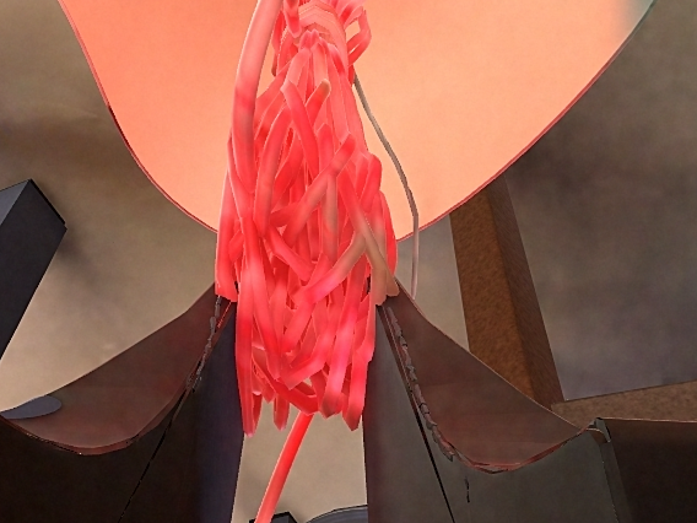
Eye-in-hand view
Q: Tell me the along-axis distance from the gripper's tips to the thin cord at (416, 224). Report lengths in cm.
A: I'd say 6.3 centimetres.
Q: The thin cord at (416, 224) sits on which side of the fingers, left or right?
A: Should be right.
